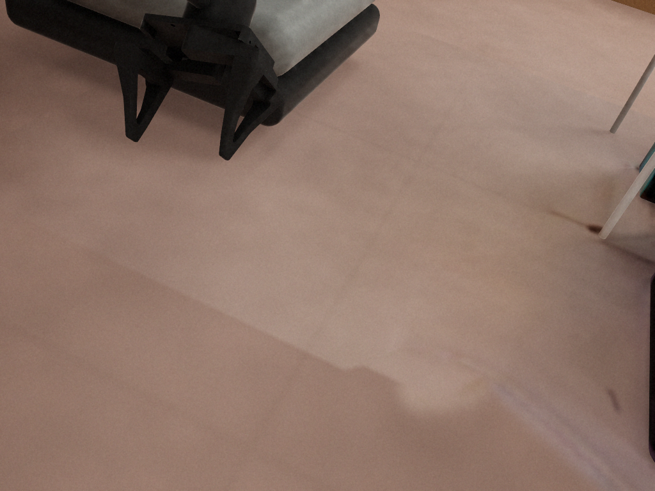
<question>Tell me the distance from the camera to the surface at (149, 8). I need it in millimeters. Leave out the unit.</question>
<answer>856</answer>
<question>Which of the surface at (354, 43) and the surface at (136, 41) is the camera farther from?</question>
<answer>surface at (354, 43)</answer>
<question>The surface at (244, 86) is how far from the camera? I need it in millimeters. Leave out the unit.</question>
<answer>474</answer>
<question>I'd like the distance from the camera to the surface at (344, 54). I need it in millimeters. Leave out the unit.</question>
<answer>1071</answer>
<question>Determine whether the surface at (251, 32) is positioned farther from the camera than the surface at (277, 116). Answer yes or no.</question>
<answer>No</answer>
